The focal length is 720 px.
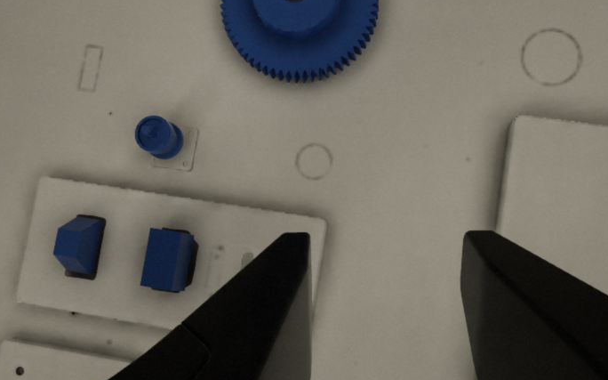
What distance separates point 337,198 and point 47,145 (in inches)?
4.82

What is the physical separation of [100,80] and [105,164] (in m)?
0.035

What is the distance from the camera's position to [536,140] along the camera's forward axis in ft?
0.861

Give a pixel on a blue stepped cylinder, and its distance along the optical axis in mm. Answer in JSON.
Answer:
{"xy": [159, 141], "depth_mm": 269}

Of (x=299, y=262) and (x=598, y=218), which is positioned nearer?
(x=299, y=262)

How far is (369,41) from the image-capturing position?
0.289 metres

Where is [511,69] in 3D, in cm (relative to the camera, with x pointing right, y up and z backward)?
(8.1, 4.7, -28.1)

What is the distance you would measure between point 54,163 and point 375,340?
14.9 centimetres

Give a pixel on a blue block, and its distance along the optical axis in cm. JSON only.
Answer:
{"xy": [68, 243], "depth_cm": 26.8}

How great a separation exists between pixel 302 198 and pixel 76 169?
0.095 metres

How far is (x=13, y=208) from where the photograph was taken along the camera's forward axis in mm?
300

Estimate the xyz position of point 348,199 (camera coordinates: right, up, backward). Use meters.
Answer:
(0.018, -0.004, -0.283)

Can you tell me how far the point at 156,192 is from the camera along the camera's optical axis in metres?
0.293

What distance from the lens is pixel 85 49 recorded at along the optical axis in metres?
0.305

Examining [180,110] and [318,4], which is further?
[180,110]

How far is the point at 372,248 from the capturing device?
10.99 inches

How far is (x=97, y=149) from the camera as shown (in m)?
0.299

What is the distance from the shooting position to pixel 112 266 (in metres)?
0.283

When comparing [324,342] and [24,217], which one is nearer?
[324,342]
